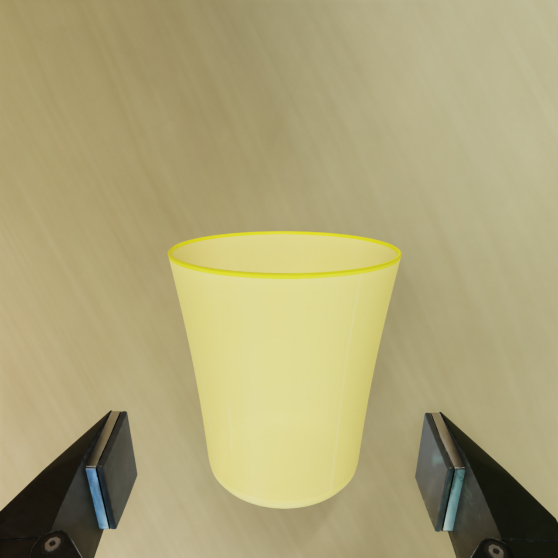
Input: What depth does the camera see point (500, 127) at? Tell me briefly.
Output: About 17.4 centimetres from the camera.
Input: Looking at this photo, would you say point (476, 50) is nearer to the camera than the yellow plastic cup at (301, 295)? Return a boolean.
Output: False
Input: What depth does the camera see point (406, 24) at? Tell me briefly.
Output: 17.8 centimetres, roughly.
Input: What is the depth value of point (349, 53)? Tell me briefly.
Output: Point (349, 53) sits about 18.3 centimetres away.
